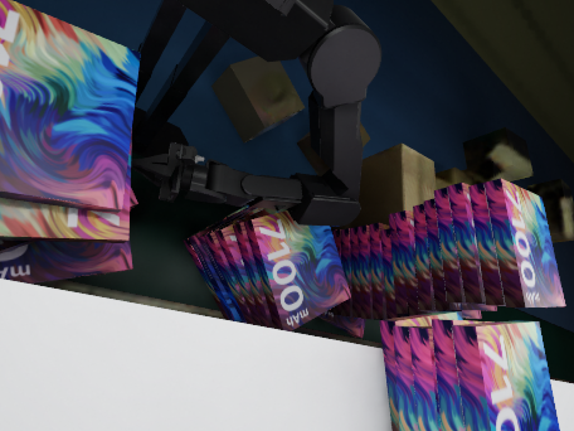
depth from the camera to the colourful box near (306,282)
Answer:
The camera is separated from the colourful box near (306,282) by 868 mm.
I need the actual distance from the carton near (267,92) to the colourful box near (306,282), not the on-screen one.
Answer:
The distance of the carton near (267,92) from the colourful box near (306,282) is about 1456 mm.
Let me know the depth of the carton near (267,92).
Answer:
The depth of the carton near (267,92) is 1993 mm.
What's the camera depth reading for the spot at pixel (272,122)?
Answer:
The spot at pixel (272,122) is at a depth of 1968 mm.
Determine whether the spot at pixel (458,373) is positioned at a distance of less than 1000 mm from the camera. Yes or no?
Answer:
Yes.
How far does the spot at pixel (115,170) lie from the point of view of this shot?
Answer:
The distance between the lens and the spot at pixel (115,170) is 498 mm.
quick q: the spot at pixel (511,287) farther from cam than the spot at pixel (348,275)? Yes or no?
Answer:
No.
